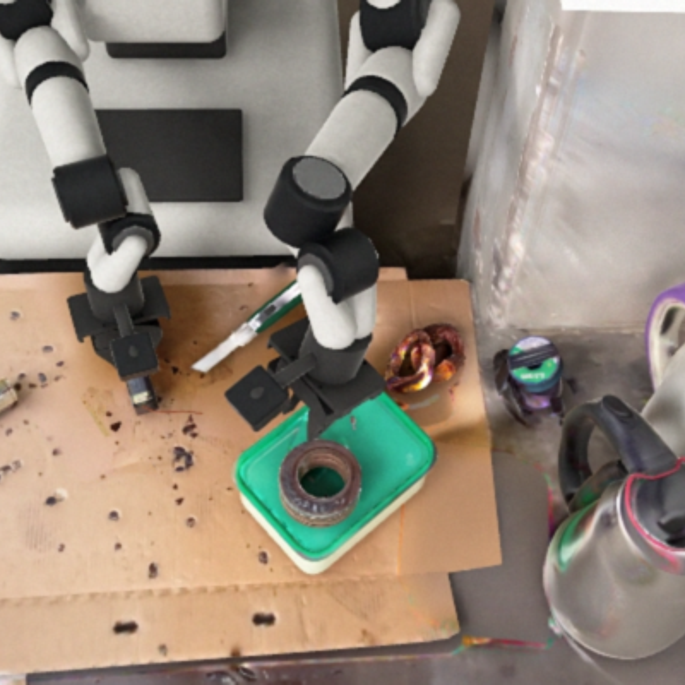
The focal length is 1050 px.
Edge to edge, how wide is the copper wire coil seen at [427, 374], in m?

0.056

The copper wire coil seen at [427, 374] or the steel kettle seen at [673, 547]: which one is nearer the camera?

steel kettle

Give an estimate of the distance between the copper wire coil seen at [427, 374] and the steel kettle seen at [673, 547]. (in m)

0.394

